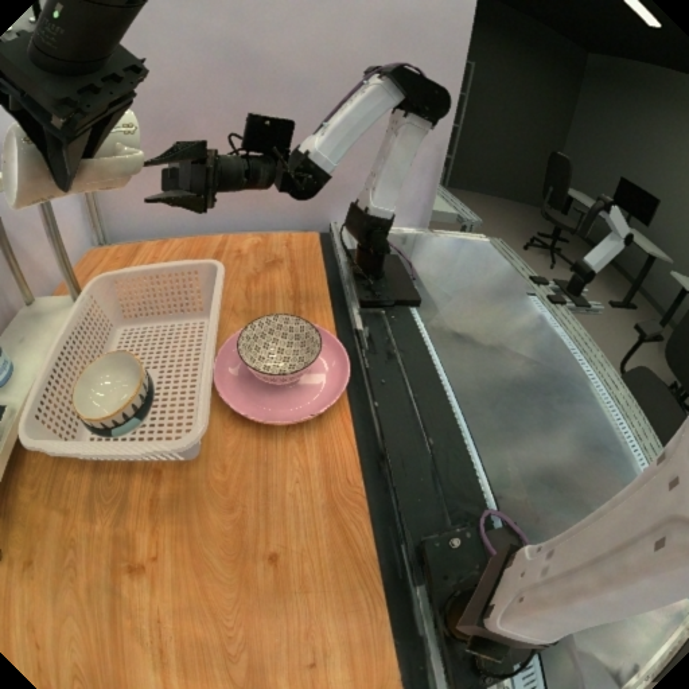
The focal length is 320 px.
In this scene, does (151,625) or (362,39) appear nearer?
(151,625)

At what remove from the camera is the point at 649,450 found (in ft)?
1.32

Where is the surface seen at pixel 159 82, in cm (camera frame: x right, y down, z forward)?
(-45.6, -64.5, 49.9)

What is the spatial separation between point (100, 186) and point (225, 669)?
19.23 inches

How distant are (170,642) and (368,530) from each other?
0.27 meters

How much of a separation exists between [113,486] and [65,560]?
131 mm

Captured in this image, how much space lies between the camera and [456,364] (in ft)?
1.70

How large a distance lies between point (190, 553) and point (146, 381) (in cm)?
21.2

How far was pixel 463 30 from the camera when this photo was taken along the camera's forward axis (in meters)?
0.49

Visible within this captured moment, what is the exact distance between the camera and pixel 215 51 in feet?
1.58

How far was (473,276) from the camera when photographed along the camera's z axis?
2.440 ft

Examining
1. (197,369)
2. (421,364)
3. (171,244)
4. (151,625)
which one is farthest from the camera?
(171,244)

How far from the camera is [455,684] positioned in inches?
6.71

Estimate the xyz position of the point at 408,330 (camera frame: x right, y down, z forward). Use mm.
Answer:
(115, -25, 563)

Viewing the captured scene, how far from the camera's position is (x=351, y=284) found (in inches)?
26.30

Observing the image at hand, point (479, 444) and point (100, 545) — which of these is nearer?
point (100, 545)

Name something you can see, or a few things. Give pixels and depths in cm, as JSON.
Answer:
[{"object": "bowl", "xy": [136, 423], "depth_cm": 31.9}, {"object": "white plastic bin", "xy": [112, 451], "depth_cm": 24.2}]

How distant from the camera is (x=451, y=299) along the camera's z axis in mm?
657
